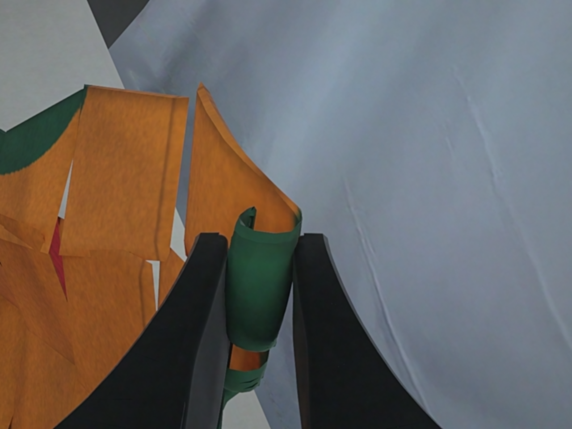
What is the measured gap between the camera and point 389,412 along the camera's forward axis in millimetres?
93

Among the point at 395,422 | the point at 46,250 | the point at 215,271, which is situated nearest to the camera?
the point at 395,422

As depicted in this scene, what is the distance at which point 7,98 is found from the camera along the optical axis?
768 mm

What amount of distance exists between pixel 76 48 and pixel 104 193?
0.674 meters

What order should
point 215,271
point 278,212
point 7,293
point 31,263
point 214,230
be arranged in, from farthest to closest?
point 7,293, point 31,263, point 214,230, point 278,212, point 215,271

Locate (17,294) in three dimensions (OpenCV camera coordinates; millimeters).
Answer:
(-142, 42, 356)

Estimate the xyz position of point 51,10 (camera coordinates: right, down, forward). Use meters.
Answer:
(-0.301, -0.262, 0.867)

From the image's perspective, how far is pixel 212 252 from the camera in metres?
0.132

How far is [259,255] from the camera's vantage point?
128 millimetres

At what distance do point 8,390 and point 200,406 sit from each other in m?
0.321

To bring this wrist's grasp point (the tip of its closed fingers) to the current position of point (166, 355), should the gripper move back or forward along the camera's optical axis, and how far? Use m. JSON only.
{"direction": "back", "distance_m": 0.042}

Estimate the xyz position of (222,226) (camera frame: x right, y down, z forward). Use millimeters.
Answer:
(-17, 3, 179)

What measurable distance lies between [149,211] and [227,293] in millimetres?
98

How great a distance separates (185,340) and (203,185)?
0.090 meters

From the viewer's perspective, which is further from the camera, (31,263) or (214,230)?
(31,263)

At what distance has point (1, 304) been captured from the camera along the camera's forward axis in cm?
42.1

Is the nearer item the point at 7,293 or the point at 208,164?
the point at 208,164

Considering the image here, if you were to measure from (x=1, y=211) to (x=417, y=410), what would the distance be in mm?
284

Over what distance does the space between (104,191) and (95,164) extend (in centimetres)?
1.7

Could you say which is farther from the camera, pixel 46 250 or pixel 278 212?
pixel 46 250

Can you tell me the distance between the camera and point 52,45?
2.762ft

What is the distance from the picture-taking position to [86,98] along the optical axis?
0.924ft

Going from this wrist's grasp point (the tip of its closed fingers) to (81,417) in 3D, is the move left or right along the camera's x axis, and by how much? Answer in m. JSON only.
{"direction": "left", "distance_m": 0.023}

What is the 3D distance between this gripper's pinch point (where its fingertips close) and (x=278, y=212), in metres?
0.012

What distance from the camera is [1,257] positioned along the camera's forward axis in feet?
1.152

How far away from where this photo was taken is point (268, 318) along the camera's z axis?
0.439ft

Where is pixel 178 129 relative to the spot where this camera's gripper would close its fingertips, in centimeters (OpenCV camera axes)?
(-3.0, -3.7, 7.2)
